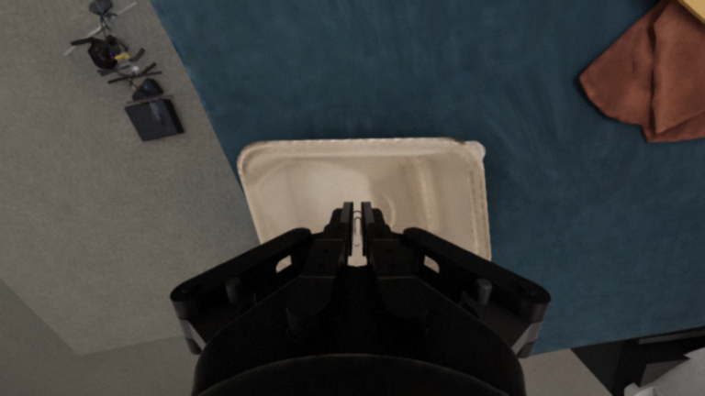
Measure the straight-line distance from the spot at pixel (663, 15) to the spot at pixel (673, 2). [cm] 0.8 cm
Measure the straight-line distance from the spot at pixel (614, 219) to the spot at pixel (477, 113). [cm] 18.8 cm
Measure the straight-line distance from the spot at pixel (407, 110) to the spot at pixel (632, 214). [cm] 25.6 cm
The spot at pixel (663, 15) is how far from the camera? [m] 0.162 m
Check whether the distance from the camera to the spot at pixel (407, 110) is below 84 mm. No
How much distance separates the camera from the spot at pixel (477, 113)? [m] 0.196 m
